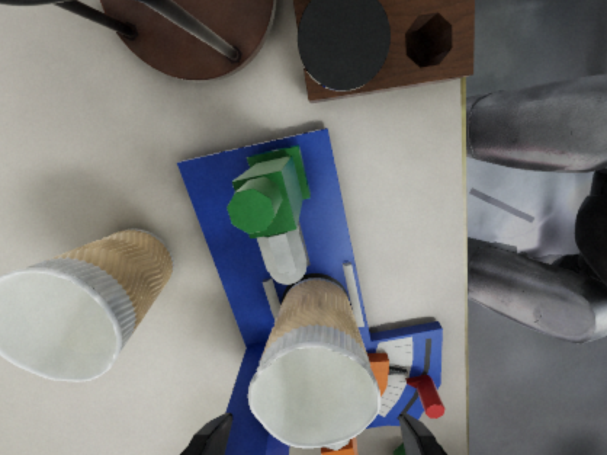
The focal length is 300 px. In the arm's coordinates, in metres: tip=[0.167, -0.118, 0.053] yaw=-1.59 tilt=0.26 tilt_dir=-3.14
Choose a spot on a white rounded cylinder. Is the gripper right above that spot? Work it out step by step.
White rounded cylinder: pixel (291, 252)
Spot straight below the gripper: (318, 307)
Offset right in the picture ≈ -0.014 m
Offset up in the picture ≈ 0.076 m
Picture right, in the arm's axes = (cos(yaw), sin(yaw)) = (cos(-1.59), sin(-1.59)) = (-0.019, -1.000)
Picture up, in the arm's axes = (-sin(yaw), cos(yaw)) = (1.000, -0.019)
Move = offset right × picture right + offset up × picture up = -0.014 × (-0.019, -1.000) + 0.076 × (1.000, -0.019) = (0.076, 0.013) m
New position = tip + move = (0.167, -0.118) + (0.076, 0.013) = (0.243, -0.105) m
Length of the move = √(0.076² + 0.013²) = 0.077 m
Lined up (within 0.02 m)? 0.077 ≥ 0.02, so no
